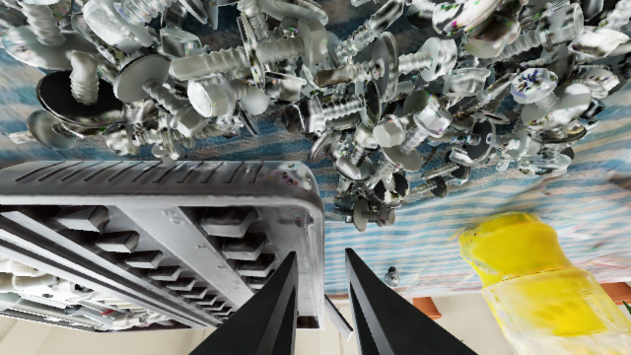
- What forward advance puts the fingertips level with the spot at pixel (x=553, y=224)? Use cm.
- 3.7 cm
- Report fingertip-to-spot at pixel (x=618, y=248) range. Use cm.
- 26.7 cm
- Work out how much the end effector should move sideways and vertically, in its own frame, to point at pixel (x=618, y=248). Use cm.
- 25.6 cm right and 4.7 cm down
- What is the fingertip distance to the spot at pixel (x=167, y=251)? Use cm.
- 8.8 cm
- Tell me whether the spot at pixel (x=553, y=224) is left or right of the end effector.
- Right
